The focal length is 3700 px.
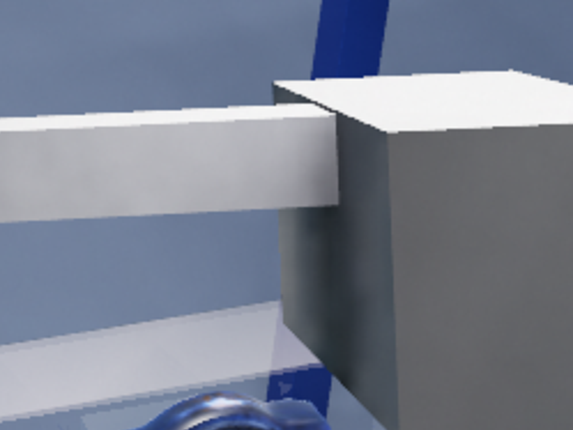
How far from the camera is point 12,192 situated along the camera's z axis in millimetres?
325

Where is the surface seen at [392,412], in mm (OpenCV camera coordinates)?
(9, 16, 299)

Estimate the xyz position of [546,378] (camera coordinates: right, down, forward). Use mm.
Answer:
(21, 13, 296)

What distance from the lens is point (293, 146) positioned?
328mm

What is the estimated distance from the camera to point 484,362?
0.29 meters

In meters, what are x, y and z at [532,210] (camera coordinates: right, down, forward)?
(0.020, 0.000, 0.295)

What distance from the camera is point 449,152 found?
294 mm

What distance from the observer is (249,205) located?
1.075 ft

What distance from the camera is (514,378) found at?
0.970 ft

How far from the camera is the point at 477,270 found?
0.29 m

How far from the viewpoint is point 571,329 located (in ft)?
0.97

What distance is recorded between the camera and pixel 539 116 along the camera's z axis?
0.30 metres
